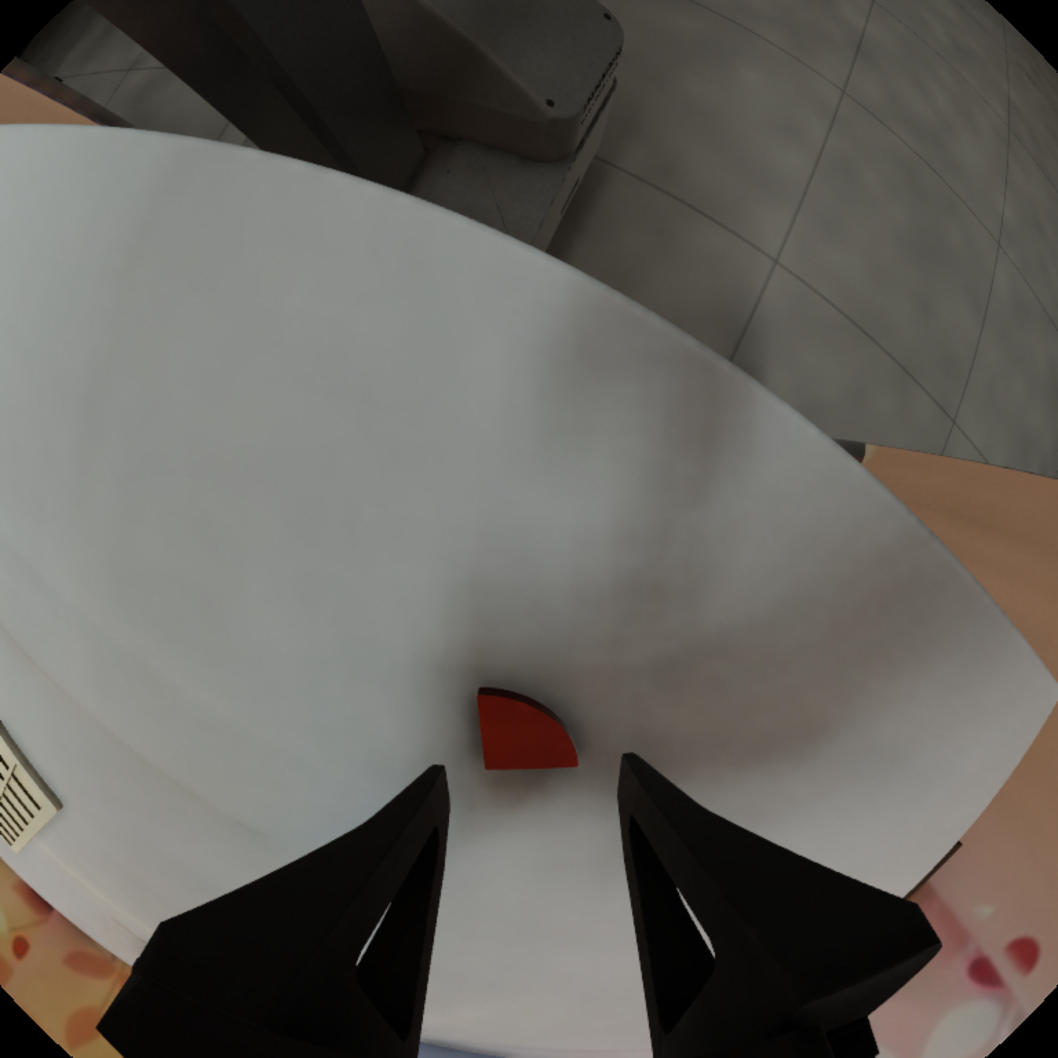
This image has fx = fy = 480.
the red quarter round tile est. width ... 2.1 cm
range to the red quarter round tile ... 11.4 cm
